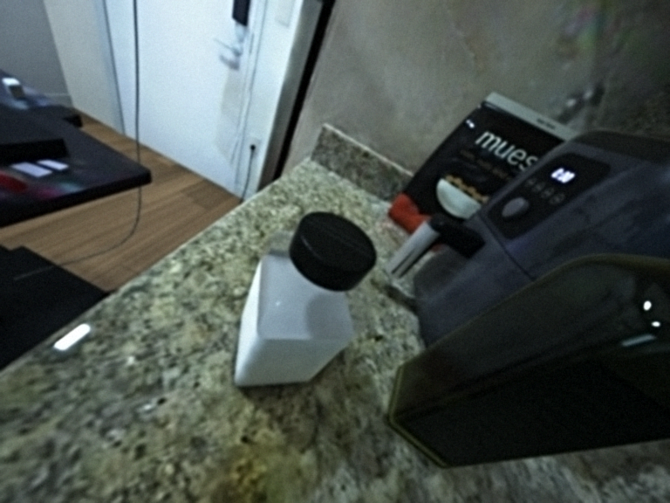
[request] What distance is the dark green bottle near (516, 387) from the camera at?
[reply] Roughly 5.5 inches.
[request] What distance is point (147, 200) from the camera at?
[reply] Roughly 56.7 inches.
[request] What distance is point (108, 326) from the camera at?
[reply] Roughly 7.4 inches.
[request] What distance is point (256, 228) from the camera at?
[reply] Roughly 13.8 inches.
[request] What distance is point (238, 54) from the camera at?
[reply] Roughly 51.6 inches.
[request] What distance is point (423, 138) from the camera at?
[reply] Roughly 22.9 inches.
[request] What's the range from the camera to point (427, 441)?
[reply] The camera is 8.0 inches from point (427, 441).
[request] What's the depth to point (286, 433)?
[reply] That's 7.4 inches.
